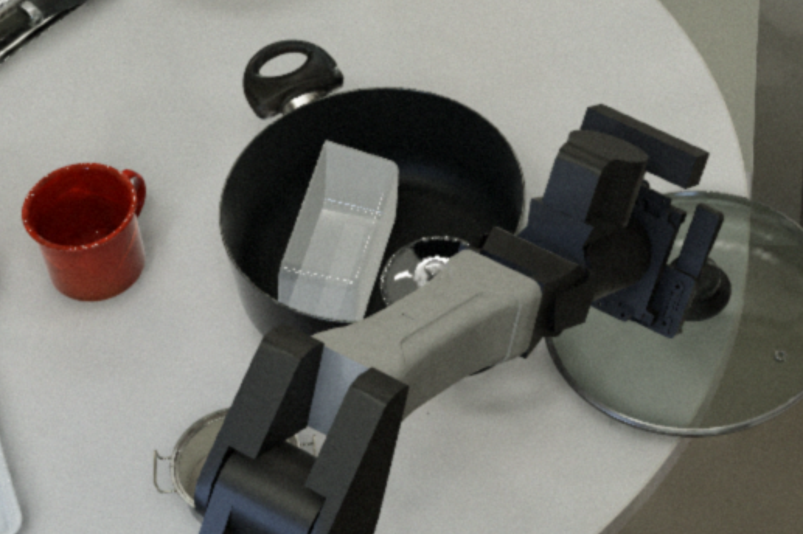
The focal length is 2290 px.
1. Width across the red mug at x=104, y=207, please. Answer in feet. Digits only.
0.3
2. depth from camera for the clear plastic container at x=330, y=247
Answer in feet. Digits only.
6.0
